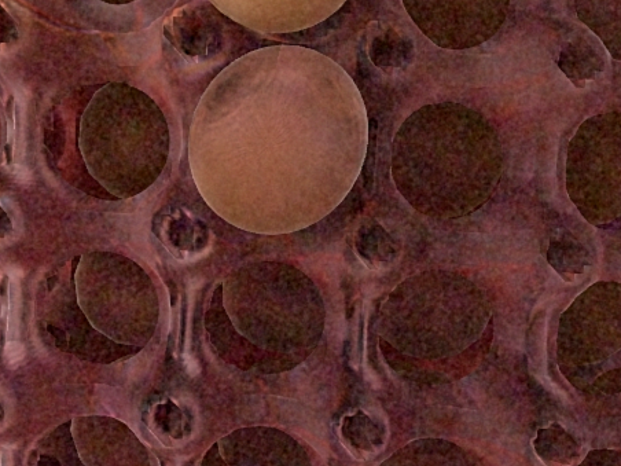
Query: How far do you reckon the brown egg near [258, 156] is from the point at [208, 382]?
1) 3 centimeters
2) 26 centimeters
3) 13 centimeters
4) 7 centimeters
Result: 4) 7 centimeters
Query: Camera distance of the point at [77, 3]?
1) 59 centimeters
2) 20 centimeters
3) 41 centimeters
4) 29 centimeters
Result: 2) 20 centimeters
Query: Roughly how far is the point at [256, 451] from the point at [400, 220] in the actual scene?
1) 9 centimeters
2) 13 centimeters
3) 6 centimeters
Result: 1) 9 centimeters
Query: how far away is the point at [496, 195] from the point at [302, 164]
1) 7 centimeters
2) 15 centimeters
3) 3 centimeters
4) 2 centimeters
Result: 1) 7 centimeters
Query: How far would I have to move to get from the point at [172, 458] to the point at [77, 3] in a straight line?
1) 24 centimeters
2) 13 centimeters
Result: 2) 13 centimeters
